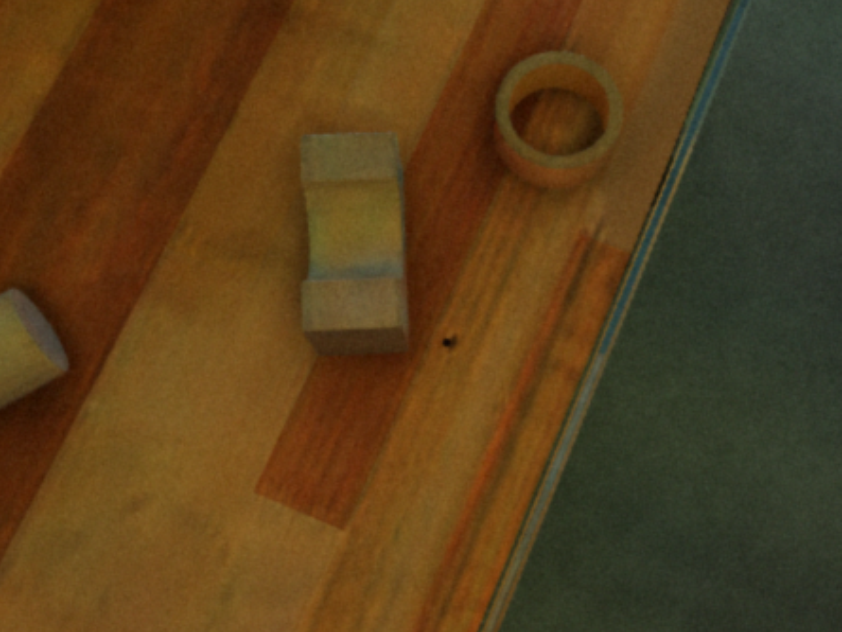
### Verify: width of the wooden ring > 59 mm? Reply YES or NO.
NO

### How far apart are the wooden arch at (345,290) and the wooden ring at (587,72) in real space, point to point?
Approx. 108 mm

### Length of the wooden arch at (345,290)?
Approx. 65 mm

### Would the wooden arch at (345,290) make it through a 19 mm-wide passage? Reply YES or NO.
NO

